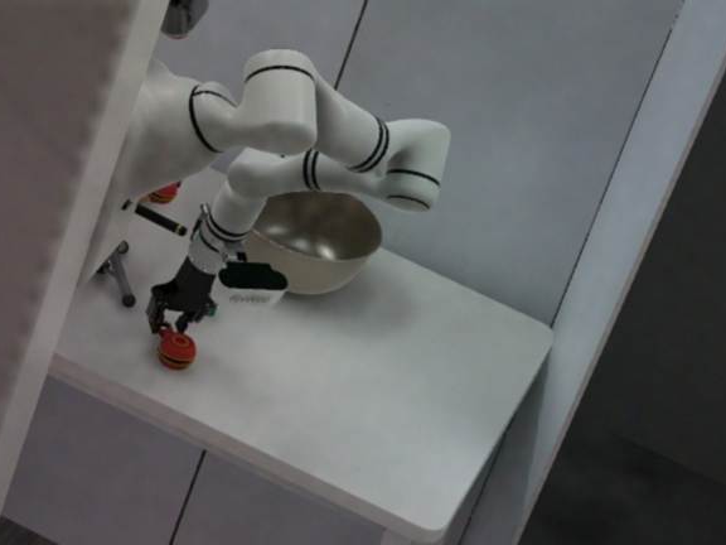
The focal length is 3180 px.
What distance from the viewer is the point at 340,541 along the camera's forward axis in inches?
189.68

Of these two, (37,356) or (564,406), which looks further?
(564,406)

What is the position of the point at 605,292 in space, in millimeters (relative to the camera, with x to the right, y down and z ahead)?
(318, 26, 4170)

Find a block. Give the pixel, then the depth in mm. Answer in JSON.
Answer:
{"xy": [169, 351], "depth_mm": 4119}

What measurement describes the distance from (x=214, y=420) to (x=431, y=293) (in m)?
0.55

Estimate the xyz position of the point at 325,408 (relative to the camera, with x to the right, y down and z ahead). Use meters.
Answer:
(-0.049, 0.178, 4.178)

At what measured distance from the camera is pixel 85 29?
3409 mm

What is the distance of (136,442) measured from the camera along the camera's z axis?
4.84m

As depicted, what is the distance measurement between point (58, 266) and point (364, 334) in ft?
2.80

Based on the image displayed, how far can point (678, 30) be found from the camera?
4.25 metres

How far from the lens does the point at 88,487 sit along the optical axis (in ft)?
16.10

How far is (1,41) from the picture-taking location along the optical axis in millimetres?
3446

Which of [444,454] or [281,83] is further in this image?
[444,454]

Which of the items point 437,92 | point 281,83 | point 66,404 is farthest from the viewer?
point 66,404

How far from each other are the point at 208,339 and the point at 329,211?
14.00 inches

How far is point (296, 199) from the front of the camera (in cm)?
449.1

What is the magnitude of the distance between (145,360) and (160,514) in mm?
793

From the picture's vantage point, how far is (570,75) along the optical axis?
14.356ft

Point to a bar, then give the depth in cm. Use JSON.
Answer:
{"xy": [174, 226], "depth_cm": 418.8}
